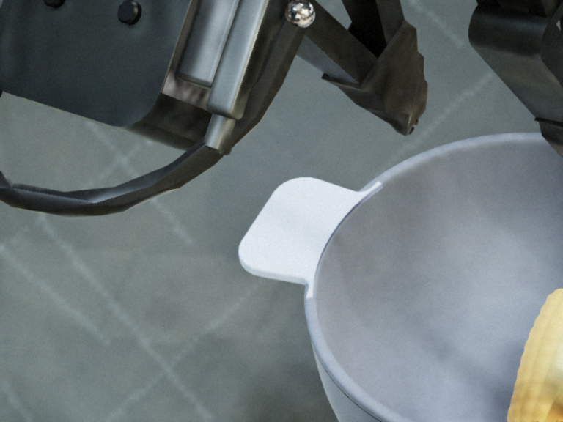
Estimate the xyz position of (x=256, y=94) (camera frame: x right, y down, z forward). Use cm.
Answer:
(-0.5, -2.3, 44.2)

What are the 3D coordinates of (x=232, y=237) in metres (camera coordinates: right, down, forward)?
(-0.016, 0.009, 0.713)

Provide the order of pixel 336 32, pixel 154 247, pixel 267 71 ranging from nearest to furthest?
pixel 267 71 → pixel 336 32 → pixel 154 247

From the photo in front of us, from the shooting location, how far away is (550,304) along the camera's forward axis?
0.63 m

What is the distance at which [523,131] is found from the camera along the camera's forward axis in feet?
2.41

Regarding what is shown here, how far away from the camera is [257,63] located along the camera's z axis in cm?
44.2

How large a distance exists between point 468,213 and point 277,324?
0.07m

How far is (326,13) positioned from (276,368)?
0.464ft

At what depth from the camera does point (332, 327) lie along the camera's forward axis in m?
0.64

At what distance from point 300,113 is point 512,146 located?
117 mm

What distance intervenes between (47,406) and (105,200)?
0.23 m

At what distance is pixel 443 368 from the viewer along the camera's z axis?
2.157 feet

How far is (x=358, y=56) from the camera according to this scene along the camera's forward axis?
58.2cm

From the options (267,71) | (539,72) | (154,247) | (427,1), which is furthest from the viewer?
(427,1)

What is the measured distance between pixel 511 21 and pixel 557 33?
0.01 metres

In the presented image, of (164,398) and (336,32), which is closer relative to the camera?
(336,32)

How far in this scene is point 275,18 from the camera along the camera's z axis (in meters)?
0.44

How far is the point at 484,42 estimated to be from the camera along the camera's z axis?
1.689 feet

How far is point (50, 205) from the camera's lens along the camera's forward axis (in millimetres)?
451

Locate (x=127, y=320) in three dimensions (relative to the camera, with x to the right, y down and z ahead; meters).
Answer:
(-0.047, 0.034, 0.691)

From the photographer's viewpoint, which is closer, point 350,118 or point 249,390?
point 249,390

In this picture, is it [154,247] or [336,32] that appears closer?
[336,32]

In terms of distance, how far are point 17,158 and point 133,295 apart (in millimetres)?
81
